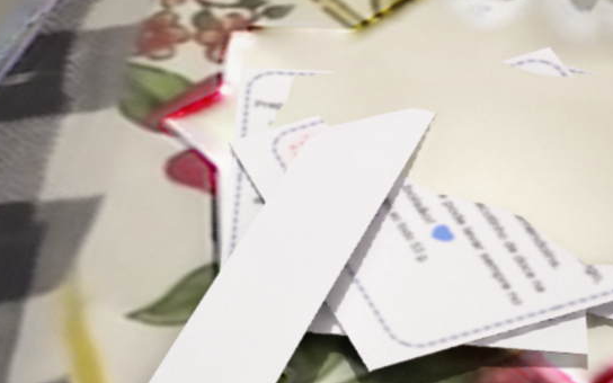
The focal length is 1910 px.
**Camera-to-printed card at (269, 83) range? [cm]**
34.5 cm.

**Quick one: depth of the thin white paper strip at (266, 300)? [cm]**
30.4 cm.

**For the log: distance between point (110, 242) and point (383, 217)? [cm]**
4.6 cm.

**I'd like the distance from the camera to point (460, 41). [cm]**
35.5 cm.

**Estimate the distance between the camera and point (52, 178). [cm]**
32.4 cm.

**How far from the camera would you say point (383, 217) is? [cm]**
32.1 cm.

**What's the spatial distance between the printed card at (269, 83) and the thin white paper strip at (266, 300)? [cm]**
5.5 cm.

